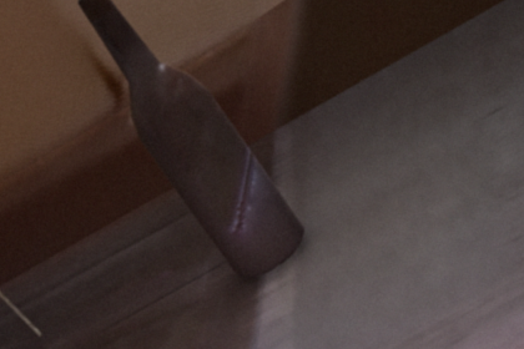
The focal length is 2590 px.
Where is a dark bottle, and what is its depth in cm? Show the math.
Pixel: (196, 126)
Endpoints: (148, 151), (217, 103)
Span in the image = √((217 - 148)² + (151 - 103)²) = 84 px
Actual span ≈ 6.3 cm
Depth = focal length · actual span / span in the image = 2590 · 6.3 / 84 = 194.2 cm
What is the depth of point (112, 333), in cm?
204.3
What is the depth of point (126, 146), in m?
2.208
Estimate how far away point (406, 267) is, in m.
1.856
